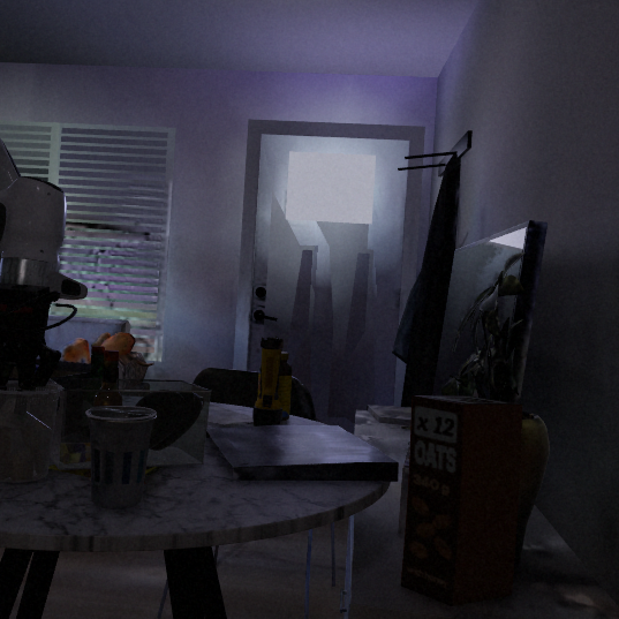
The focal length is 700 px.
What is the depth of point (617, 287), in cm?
150.2
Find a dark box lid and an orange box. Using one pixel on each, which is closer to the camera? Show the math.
Dark box lid: at (309, 450), depth ≈ 123.8 cm
Orange box: at (482, 467), depth ≈ 103.7 cm
Depths: 103.7 < 123.8
Answer: orange box
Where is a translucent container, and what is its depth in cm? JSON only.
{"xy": [20, 459], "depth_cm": 103.0}
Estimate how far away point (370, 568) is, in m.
1.138
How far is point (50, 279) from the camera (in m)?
1.049
